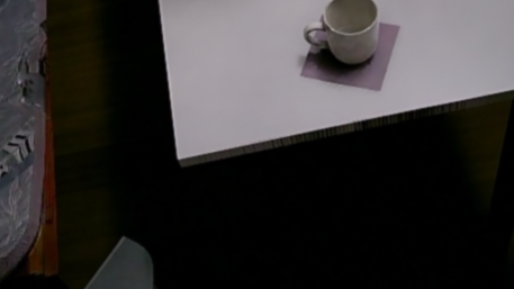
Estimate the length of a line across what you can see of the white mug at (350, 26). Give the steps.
Physical size ≈ 8.8 cm
Opposite edges: (324, 12), (377, 41)
Apparent size = √((377 - 324)² + (41 - 12)²) = 60 px
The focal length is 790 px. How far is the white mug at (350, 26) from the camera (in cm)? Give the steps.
Distance from the camera = focal length · physical size / apparent size = 790 · 8.8 / 60 = 115.9 cm
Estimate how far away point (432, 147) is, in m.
1.847
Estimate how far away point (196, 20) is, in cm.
129.4
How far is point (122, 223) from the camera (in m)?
1.958
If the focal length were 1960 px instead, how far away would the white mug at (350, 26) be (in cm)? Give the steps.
Distance from the camera = focal length · physical size / apparent size = 1960 · 8.8 / 60 = 287.5 cm
